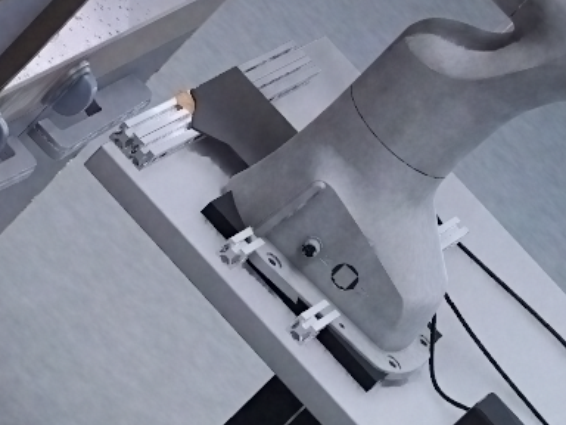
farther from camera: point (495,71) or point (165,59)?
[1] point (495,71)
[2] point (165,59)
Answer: [2]
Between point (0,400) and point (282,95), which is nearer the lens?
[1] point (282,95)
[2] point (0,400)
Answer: [1]
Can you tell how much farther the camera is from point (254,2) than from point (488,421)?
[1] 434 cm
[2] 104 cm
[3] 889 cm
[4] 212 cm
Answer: [4]
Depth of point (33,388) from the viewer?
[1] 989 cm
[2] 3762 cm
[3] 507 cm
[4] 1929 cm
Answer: [3]
